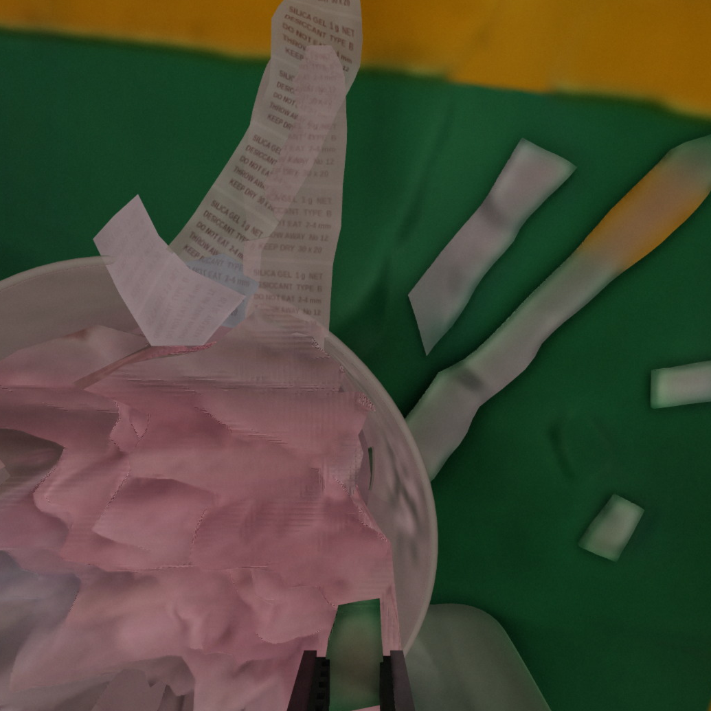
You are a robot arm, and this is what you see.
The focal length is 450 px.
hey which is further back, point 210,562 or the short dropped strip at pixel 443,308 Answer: The short dropped strip at pixel 443,308.
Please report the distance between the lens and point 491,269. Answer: 8.5 in.
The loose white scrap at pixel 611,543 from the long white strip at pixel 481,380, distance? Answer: 4.7 in.
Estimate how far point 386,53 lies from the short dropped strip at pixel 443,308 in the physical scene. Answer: 4.4 in.
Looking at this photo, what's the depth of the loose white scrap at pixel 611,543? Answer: 9.4 in.
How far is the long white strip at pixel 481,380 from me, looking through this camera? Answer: 8.5 in.
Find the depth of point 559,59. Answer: 7.8 in.
